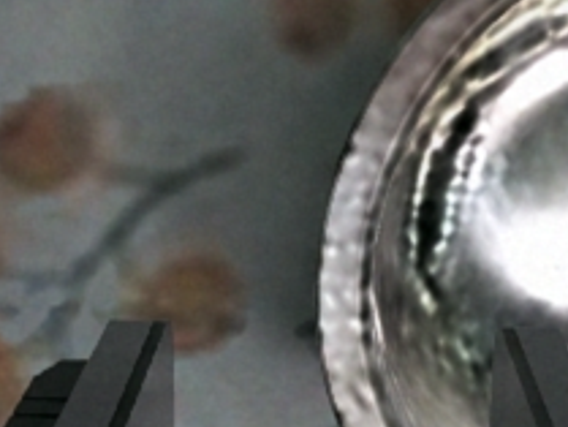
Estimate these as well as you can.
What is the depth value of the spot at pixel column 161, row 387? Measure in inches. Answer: ~6 in.
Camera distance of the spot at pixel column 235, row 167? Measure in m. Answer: ~0.26 m.
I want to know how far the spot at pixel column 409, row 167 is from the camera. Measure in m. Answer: ~0.25 m.
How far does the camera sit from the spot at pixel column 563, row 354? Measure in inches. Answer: ~6 in.
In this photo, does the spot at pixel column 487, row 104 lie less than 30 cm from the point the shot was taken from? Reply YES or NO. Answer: YES.
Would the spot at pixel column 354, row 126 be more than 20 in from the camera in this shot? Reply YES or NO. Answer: NO.
